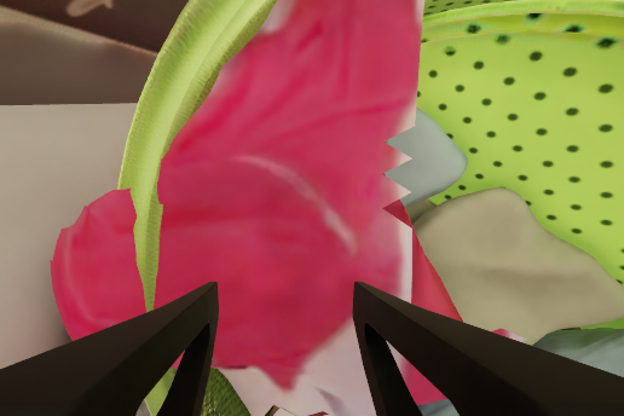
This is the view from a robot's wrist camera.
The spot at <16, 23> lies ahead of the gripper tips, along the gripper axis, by 25.6 cm.
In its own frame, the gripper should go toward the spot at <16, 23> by 27.8 cm to the left and 15.0 cm up.
